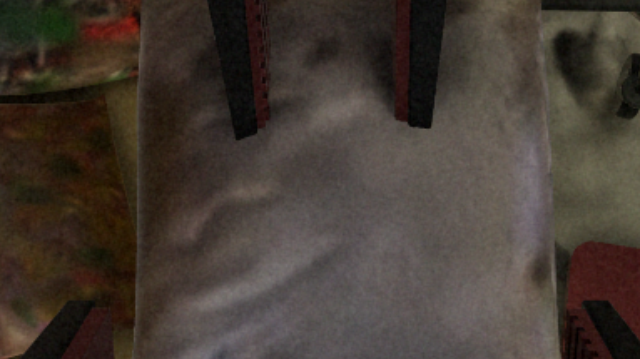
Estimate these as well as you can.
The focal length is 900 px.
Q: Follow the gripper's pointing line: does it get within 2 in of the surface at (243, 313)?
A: Yes
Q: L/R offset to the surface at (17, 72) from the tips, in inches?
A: 6.2 in to the left
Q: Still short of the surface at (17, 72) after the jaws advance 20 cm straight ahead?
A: Yes
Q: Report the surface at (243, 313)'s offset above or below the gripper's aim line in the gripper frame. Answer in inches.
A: 0.6 in down
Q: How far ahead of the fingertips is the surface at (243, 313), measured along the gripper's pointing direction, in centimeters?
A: 4.1 cm
